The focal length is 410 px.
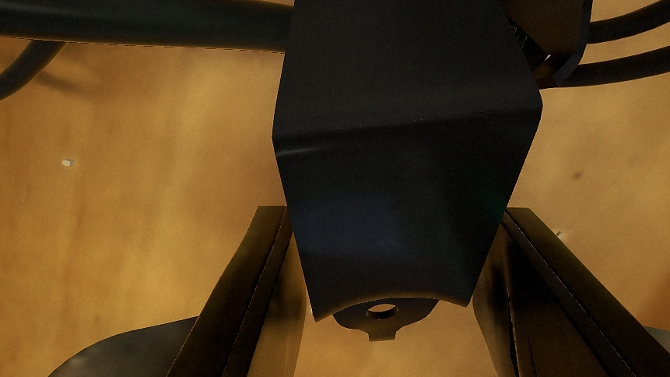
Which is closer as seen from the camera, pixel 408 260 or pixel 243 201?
pixel 408 260

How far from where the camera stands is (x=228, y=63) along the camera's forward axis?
11.6 centimetres

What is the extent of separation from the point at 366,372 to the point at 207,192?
84 millimetres

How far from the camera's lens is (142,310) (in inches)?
5.60

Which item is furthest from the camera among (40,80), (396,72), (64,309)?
(64,309)

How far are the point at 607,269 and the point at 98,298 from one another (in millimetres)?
169

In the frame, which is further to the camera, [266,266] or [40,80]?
[40,80]

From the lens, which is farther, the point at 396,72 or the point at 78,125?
the point at 78,125

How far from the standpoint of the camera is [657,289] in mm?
129

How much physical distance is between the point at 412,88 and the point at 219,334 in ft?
0.100

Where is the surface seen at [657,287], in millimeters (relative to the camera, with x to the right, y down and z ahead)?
(106, 32, 129)

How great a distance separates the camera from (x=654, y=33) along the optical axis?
106 millimetres

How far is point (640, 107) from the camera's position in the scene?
0.112 meters

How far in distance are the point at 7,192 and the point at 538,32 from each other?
153 mm

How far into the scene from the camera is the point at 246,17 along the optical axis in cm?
6.3

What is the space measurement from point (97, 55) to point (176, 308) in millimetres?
82

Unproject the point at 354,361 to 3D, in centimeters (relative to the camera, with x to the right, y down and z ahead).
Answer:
(0.7, 6.1, 14.4)

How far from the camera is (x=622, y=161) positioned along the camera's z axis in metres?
0.117

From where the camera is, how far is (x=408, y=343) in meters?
0.140

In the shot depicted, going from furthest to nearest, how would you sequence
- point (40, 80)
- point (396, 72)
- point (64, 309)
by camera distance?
point (64, 309), point (40, 80), point (396, 72)

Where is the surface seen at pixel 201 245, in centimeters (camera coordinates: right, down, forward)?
(-4.3, 1.8, 13.4)

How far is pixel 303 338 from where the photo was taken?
0.142 metres

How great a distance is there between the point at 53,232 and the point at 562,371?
14.7cm
